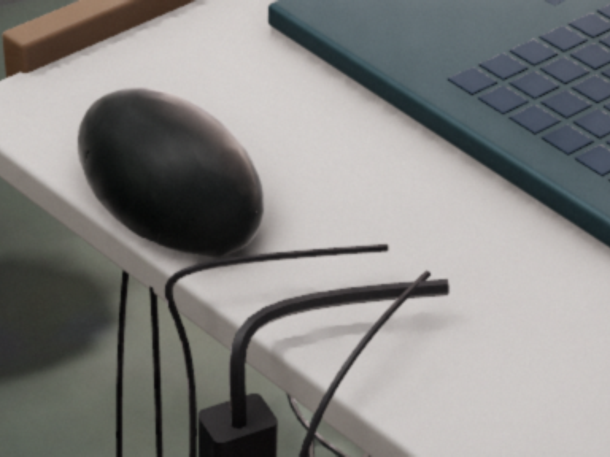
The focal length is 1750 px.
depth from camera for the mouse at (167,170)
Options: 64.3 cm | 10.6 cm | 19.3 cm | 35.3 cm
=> 64.3 cm
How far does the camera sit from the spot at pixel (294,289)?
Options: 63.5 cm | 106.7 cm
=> 63.5 cm
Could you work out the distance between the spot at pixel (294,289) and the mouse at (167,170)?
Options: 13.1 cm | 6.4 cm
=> 6.4 cm
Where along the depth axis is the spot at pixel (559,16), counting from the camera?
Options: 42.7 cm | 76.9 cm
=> 76.9 cm
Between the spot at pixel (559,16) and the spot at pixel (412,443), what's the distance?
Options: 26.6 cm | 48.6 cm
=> 26.6 cm
